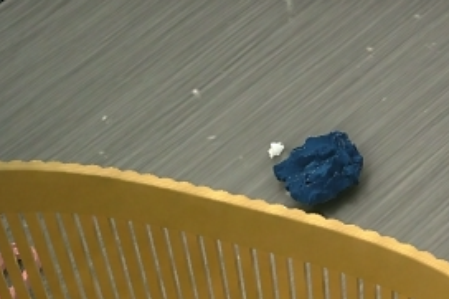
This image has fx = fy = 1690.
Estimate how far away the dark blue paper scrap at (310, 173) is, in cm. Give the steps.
True span ≈ 4.3 cm
Endpoints: (284, 188), (356, 147)
Apparent span = √((356 - 284)² + (188 - 147)²) = 83 px
Distance = focal length × true span / apparent span = 1690 × 4.3 / 83 = 87.6 cm
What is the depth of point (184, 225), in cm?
48.6
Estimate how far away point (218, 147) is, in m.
0.875
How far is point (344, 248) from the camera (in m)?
0.469
